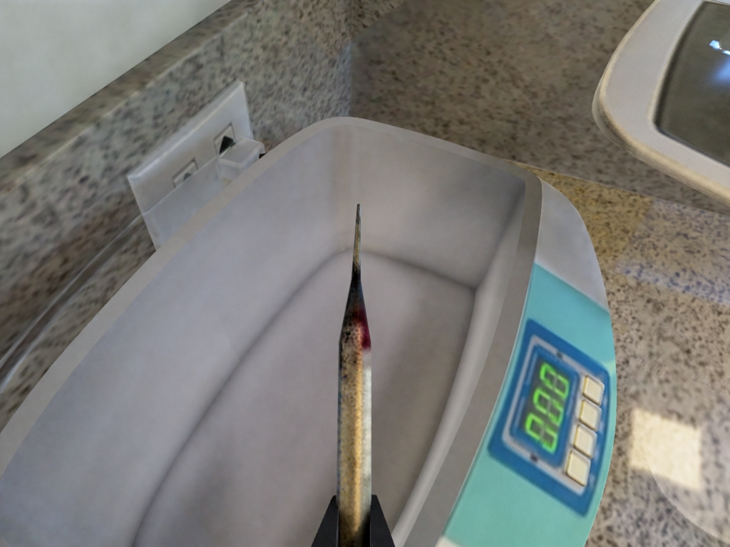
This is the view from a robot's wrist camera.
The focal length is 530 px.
closer one? the surface at (361, 393) / the surface at (220, 230)
the surface at (361, 393)
From this vantage point, how far off is the surface at (119, 228)? Round it.
0.31 metres
Range to the surface at (68, 355)? Round it.
0.21 metres
what is distance between the surface at (142, 507) and the surface at (220, 230)
Round it.
0.14 metres
How far is the surface at (68, 355) located from the surface at (119, 228)? Round it.
0.12 metres
Of the surface at (620, 544) and the surface at (142, 507), is the latter farther from the camera?
no
How far away does the surface at (284, 424) sit from the point where this was shot? Round it.
0.29 metres
need distance the surface at (284, 424) to the surface at (361, 393)
Round it.
0.18 metres
